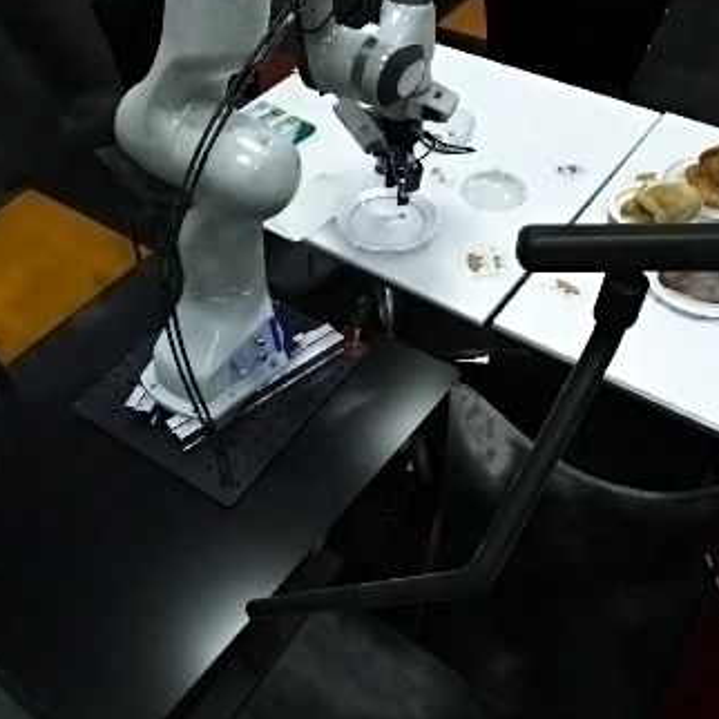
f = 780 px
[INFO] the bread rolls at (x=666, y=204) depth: 1.38 m
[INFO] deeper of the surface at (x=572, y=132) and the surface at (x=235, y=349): the surface at (x=572, y=132)
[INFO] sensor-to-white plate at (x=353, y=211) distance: 1.47 m
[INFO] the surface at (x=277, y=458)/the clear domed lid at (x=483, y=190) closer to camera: the surface at (x=277, y=458)
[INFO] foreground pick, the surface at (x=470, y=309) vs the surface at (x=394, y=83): the surface at (x=394, y=83)
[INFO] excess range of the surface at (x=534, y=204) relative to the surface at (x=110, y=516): 0.47 m
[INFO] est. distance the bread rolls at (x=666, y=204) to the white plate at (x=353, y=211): 0.54 m
